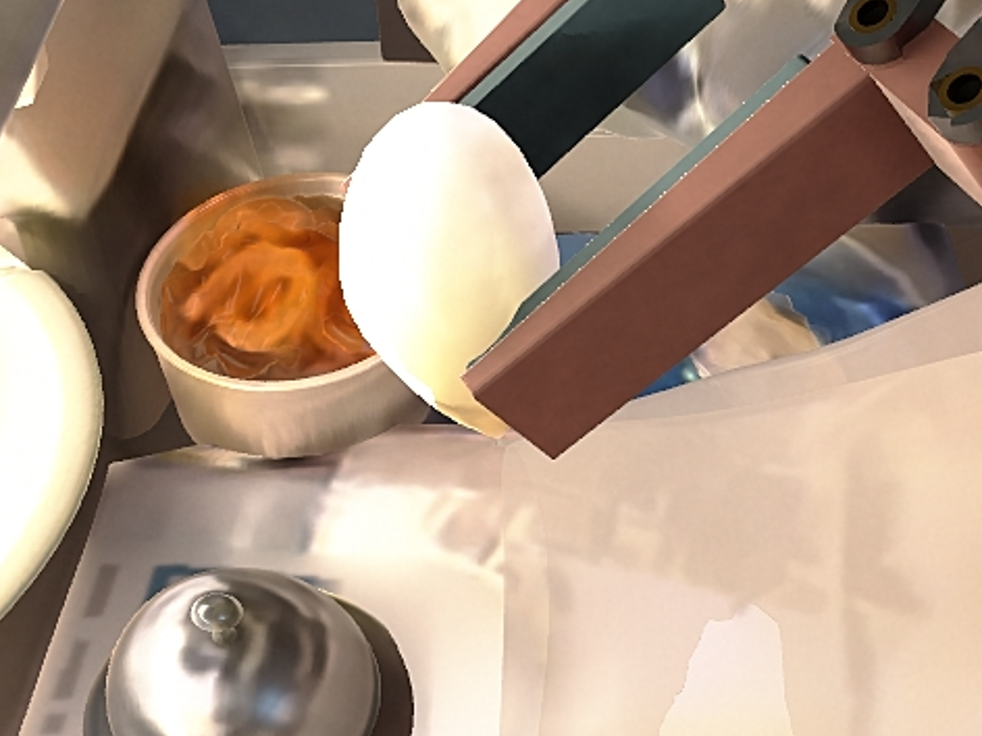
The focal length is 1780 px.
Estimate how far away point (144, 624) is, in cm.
43.9
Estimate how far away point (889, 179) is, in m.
0.228
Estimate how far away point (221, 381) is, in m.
0.514
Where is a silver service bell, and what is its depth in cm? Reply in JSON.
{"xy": [213, 687], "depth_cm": 42.1}
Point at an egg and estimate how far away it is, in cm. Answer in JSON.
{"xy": [467, 273], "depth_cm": 23.1}
